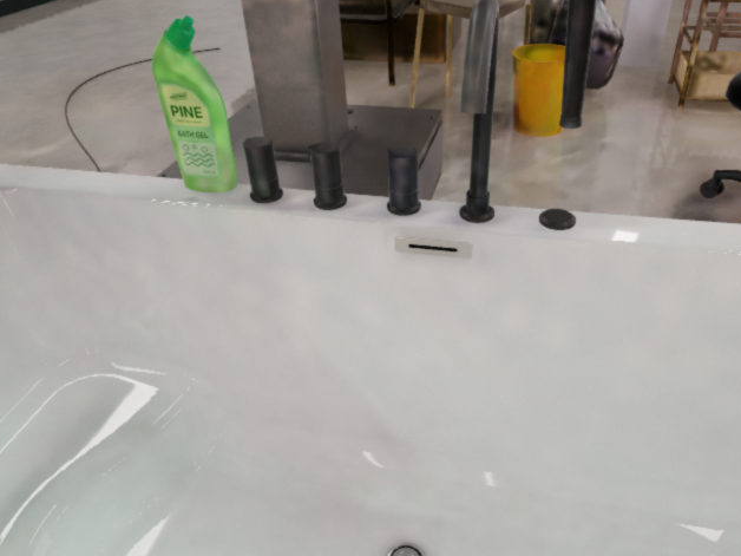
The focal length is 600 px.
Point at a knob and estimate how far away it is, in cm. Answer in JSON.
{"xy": [258, 149], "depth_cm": 79.6}
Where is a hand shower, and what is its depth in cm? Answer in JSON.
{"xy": [584, 25], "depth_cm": 62.8}
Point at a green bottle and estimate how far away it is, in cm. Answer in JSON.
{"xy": [195, 124], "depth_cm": 81.5}
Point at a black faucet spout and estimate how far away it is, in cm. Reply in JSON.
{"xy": [483, 11], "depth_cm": 53.2}
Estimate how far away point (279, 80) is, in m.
1.20
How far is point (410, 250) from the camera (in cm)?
79.3
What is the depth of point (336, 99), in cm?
127.1
